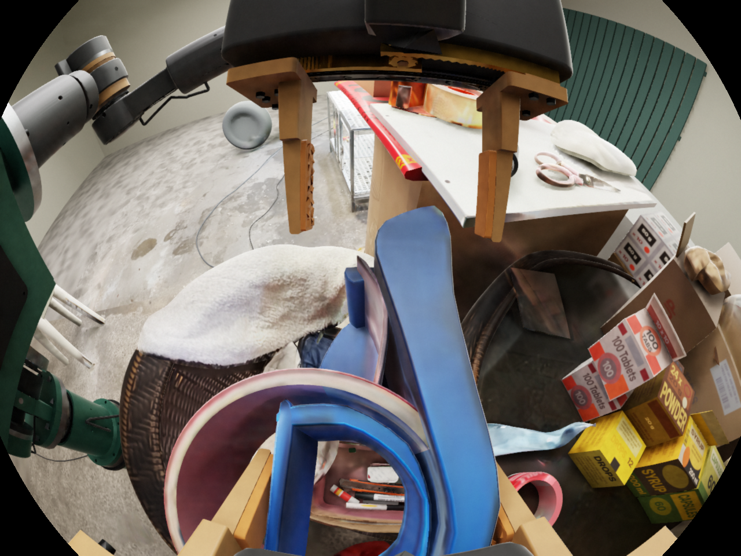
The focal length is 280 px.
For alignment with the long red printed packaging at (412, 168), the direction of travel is right.
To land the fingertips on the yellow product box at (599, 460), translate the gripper thirteen inches to the right, eight inches down and five inches forward.
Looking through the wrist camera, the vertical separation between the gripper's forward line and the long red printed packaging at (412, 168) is six inches up.
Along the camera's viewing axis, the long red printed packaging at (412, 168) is twelve inches out.
